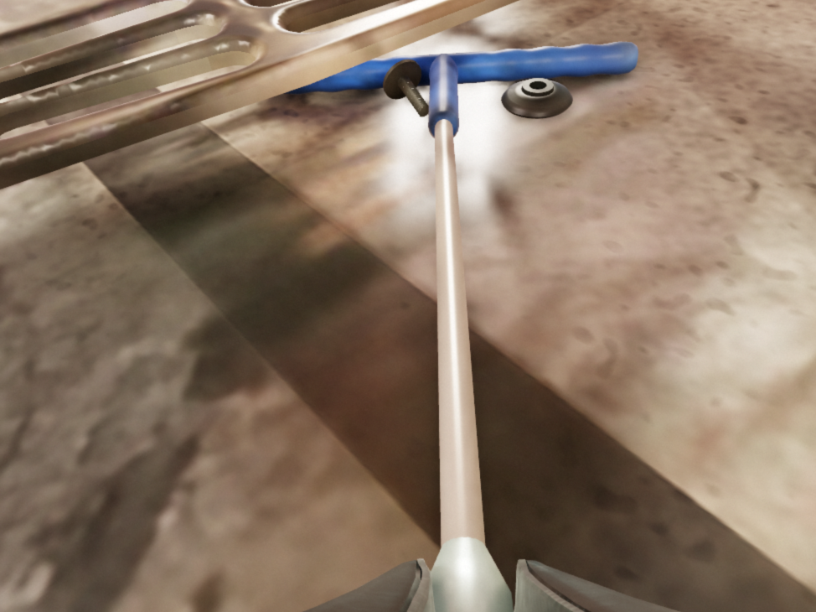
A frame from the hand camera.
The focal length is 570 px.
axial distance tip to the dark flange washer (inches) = 7.6
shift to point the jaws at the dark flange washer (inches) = 1.8 right; 5.0 up
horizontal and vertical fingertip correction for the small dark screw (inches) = 0.6 left; 5.5 up
